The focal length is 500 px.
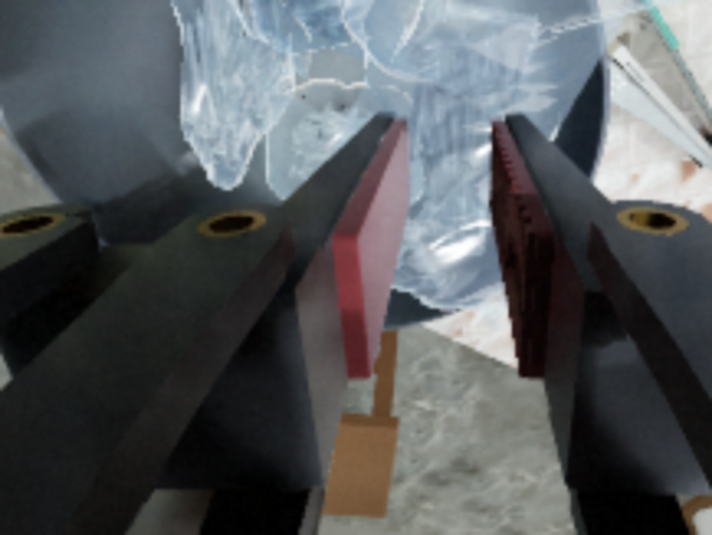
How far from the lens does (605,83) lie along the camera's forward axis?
0.475ft

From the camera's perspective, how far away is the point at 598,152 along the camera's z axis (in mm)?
162

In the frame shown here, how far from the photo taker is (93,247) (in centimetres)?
5.4

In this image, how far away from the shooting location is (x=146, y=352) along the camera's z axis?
0.03 metres

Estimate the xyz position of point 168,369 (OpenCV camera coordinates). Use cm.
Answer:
(-1.0, 0.5, 3.1)

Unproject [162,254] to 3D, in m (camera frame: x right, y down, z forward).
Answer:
(-0.015, -0.002, 0.044)

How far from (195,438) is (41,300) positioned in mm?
19

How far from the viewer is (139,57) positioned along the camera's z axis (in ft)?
0.68

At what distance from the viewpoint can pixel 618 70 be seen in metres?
0.18

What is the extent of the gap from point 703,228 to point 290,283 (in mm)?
37

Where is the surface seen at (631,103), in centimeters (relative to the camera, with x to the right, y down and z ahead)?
(12.0, -7.2, 18.8)

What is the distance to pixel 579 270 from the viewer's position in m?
0.04

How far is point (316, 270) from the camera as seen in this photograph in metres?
0.05

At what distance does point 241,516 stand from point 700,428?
0.05m

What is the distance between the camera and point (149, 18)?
0.20 m

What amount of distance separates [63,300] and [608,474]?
5.4cm
